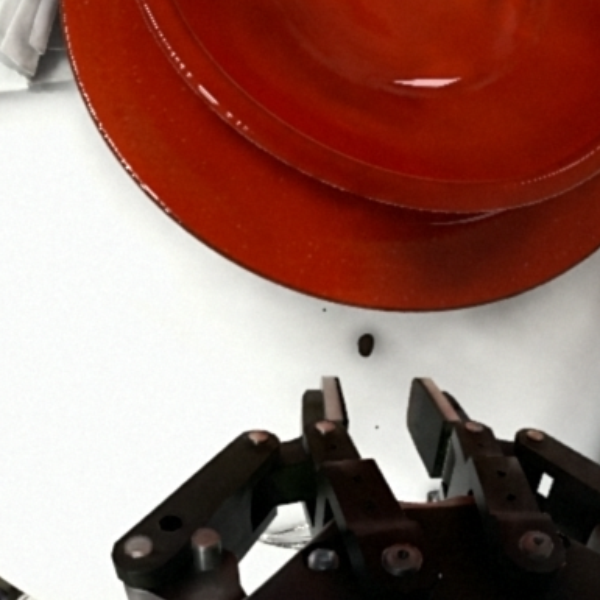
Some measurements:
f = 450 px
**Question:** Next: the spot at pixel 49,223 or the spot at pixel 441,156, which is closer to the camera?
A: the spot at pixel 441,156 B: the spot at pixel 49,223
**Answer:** A

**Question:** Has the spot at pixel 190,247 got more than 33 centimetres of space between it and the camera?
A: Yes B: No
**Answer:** B

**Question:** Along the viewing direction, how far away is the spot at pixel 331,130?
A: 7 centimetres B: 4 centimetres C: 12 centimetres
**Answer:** C

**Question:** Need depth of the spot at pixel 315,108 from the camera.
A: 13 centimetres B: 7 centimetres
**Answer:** A

